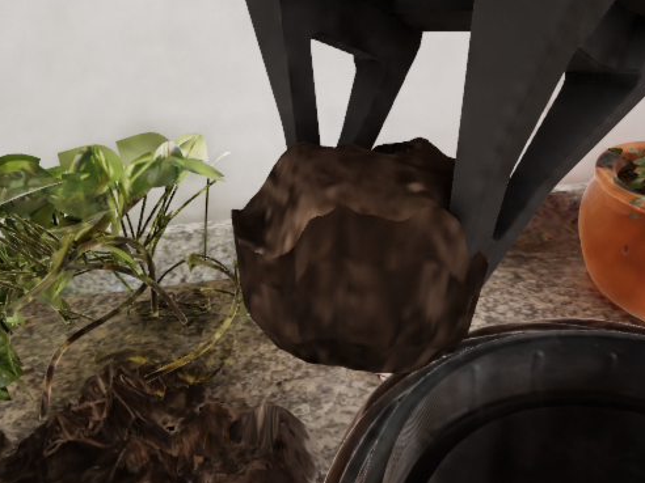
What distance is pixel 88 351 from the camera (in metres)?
0.444

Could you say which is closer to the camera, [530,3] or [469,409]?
[530,3]

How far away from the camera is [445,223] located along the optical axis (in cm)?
10.2

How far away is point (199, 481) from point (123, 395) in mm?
110

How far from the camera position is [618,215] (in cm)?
42.6

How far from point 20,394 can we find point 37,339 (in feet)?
0.257

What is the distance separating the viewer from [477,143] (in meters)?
0.093

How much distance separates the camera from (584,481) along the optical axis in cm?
20.7

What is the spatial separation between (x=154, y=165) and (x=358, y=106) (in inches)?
9.87

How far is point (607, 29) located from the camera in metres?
0.097

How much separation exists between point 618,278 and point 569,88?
395 mm

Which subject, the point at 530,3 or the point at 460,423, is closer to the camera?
the point at 530,3

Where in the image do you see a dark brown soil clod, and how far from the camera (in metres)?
[321, 244], 0.108 metres

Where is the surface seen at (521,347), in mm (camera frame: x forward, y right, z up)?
(188, 80, -42)

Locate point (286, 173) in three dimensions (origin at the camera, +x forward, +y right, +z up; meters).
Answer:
(0.117, -0.009, 0.018)

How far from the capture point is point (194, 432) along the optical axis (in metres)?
0.333

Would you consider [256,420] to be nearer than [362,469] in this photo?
No

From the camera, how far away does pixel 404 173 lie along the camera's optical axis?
11.0 centimetres
